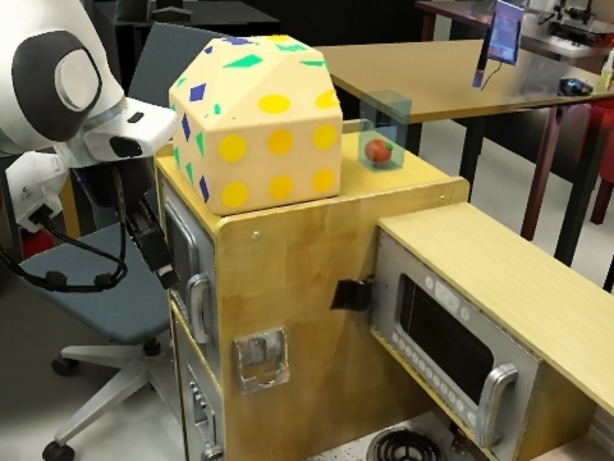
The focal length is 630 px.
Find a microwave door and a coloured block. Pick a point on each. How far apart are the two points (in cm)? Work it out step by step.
Microwave door: pixel (427, 302), depth ≈ 81.6 cm
Coloured block: pixel (224, 145), depth ≈ 74.2 cm
Difference in the image plane ≈ 31.2 cm
Depth difference = 81.6 - 74.2 = 7.4 cm
Straight-line distance = √(difference in the image plane² + depth difference²) = √(31.2² + 7.4²) = 32.1 cm
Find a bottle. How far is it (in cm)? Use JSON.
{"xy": [604, 78], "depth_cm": 175.3}
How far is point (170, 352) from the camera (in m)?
1.851
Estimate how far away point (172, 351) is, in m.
1.858
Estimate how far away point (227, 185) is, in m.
0.769
